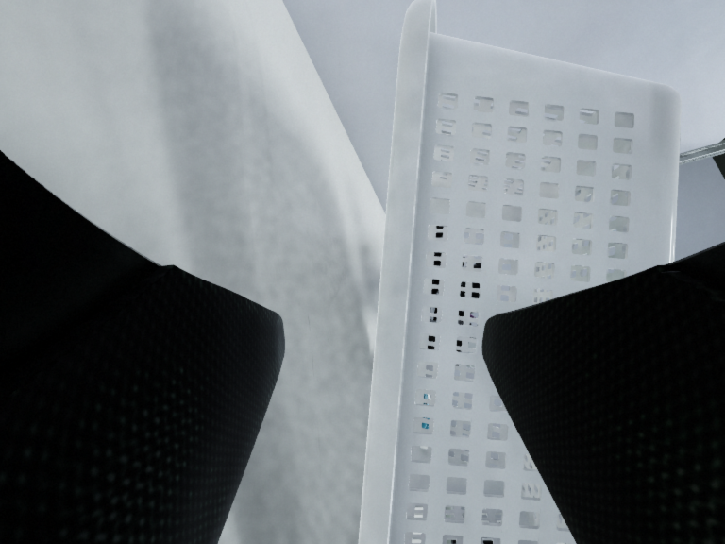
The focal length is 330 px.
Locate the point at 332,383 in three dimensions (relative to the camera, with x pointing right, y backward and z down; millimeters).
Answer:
(-21, -238, 80)

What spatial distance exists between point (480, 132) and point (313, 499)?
23.7cm

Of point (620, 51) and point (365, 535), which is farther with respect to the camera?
point (620, 51)

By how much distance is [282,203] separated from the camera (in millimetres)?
230

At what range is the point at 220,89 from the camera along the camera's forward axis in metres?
0.18

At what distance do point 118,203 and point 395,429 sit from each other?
0.11 meters

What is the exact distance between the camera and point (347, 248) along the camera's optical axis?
38.8 centimetres

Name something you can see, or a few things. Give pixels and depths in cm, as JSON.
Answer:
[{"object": "white plastic basket", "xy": [399, 467], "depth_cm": 12.0}]

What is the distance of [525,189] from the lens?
0.13 metres

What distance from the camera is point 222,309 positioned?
0.06 meters

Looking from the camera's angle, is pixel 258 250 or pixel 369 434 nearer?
pixel 369 434

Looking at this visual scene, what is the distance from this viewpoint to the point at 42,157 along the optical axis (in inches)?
3.31

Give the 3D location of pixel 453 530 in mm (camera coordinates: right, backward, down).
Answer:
(33, -120, 93)

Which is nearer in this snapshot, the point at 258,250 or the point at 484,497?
the point at 484,497

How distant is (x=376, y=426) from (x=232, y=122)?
0.575 ft

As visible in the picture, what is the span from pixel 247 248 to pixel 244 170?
5.0cm

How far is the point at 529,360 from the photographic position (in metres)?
0.07

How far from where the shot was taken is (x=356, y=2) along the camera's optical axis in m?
0.39
